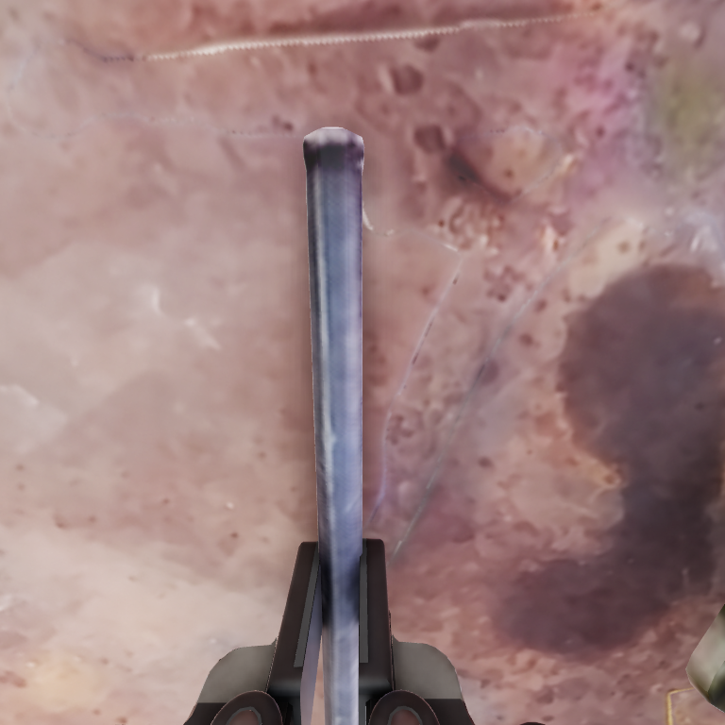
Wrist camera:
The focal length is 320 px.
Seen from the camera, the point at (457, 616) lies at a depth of 0.118 m.
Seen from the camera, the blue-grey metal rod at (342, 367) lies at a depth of 0.071 m.
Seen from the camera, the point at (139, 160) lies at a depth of 0.088 m.
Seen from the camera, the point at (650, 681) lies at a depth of 0.123 m.
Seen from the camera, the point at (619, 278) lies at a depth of 0.093 m.
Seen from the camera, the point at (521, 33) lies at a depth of 0.081 m.
